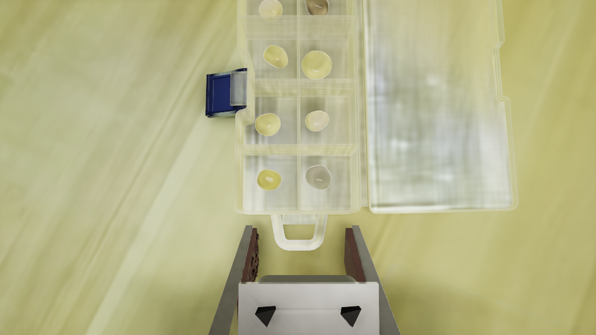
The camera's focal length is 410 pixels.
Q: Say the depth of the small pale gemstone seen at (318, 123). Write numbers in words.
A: Twenty-two centimetres
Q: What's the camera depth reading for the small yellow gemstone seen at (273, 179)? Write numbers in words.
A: Twenty-two centimetres
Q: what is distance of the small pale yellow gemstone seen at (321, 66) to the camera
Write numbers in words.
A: Twenty-three centimetres
